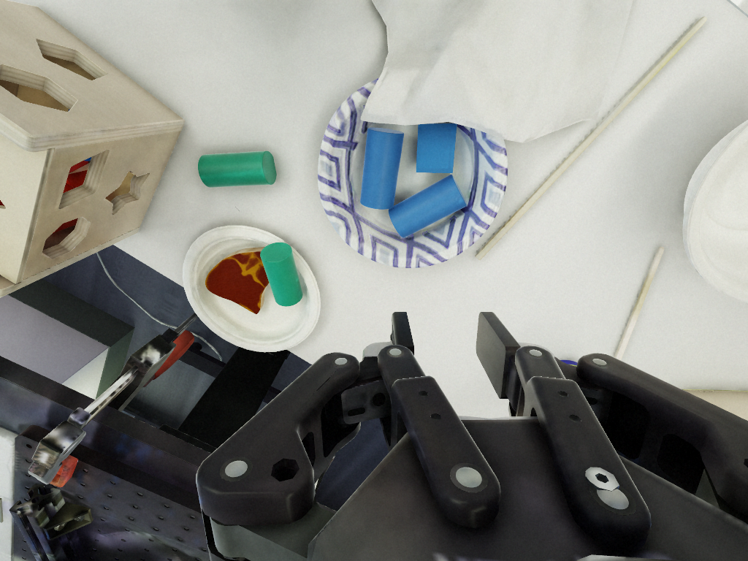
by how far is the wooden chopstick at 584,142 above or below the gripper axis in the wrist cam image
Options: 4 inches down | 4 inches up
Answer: 4 inches up
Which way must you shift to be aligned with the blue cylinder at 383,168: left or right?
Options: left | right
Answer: left
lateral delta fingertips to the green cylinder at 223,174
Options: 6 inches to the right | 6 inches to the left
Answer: 6 inches to the left
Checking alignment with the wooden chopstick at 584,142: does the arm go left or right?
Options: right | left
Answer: right
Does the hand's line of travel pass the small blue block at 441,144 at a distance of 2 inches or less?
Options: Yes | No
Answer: No
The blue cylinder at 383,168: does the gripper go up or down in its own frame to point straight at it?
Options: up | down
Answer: up
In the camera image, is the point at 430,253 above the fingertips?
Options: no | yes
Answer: yes
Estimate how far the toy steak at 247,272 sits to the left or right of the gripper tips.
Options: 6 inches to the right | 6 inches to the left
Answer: 6 inches to the left
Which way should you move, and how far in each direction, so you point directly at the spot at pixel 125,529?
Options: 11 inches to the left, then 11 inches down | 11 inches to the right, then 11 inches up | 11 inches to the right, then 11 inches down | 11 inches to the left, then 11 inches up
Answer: 11 inches to the left, then 11 inches down
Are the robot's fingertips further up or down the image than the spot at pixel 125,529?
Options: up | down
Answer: up
